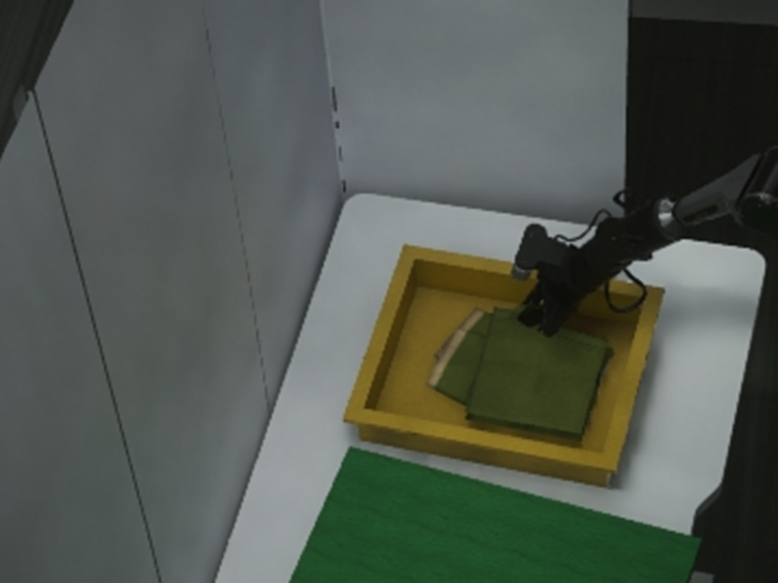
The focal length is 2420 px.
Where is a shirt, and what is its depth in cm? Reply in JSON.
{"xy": [492, 364], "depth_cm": 322.9}
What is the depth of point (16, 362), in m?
2.295
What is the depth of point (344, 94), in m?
3.346
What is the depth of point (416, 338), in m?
3.314
